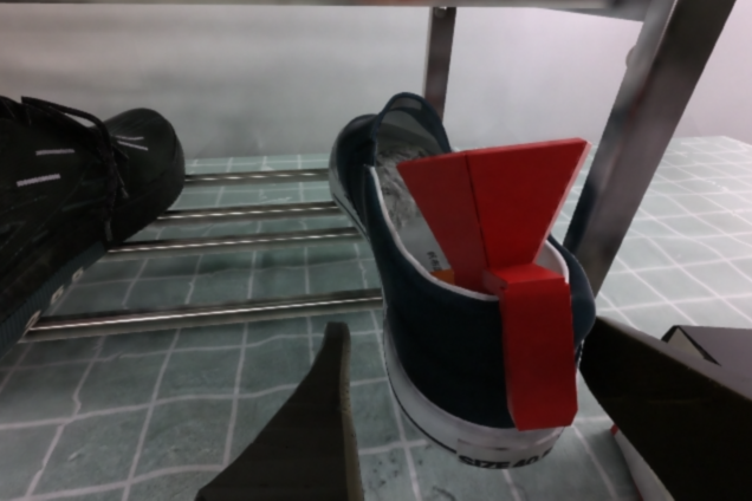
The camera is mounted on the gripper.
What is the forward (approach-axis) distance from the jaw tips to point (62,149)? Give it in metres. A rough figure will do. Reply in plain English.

The axial distance from the jaws to point (62,149) is 0.11 metres.

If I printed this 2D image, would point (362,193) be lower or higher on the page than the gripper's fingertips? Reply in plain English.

In the 2D image, point (362,193) appears higher than the gripper's fingertips.

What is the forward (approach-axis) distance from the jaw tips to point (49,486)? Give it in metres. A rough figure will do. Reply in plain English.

The axial distance from the jaws to point (49,486) is 0.05 metres.

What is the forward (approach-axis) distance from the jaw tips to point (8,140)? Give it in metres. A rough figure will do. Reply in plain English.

The axial distance from the jaws to point (8,140) is 0.08 metres.

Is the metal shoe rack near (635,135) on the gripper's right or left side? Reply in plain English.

The metal shoe rack near (635,135) is positioned to the gripper's right.

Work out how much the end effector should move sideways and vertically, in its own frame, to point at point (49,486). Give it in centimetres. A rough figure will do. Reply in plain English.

The sideways and vertical offset from the gripper's axis to point (49,486) is 18 centimetres to the left and 11 centimetres down.

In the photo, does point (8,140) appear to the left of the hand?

Yes

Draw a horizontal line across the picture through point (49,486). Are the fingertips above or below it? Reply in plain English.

In the picture, the fingertips are above point (49,486).

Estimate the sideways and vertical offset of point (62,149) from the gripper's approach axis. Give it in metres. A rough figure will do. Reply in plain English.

To center point (62,149) on the tool axis, the gripper moves 0.18 metres to the left and 0.05 metres up.

